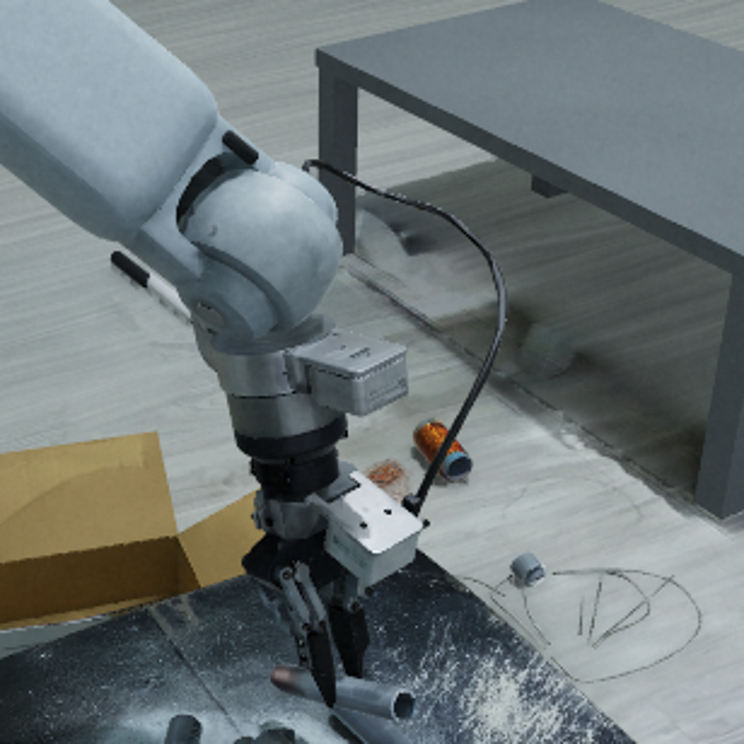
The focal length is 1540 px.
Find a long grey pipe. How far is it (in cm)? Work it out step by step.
Location: (375, 704)
Endpoints: (336, 691), (415, 707)
Apparent size = √((415 − 336)² + (707 − 691)²) = 81 px
Real size ≈ 5.3 cm
Depth = focal length × real size ÷ apparent size = 1540 × 5.3 ÷ 81 = 100.8 cm
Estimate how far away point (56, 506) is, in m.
1.538
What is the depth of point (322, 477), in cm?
92.0
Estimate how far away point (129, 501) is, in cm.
155.0
